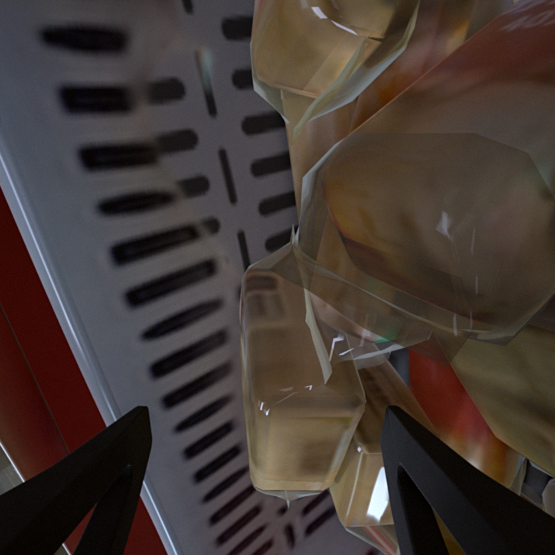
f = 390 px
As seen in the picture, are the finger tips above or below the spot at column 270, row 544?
above
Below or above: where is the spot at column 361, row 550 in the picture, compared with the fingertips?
below
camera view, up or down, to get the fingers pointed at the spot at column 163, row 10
up
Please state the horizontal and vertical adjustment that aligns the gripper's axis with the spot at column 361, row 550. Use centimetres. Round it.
5 cm right, 17 cm down
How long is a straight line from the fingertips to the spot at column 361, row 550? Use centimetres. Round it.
around 19 cm
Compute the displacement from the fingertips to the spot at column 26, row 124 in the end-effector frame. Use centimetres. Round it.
6 cm left, 8 cm up, 3 cm forward
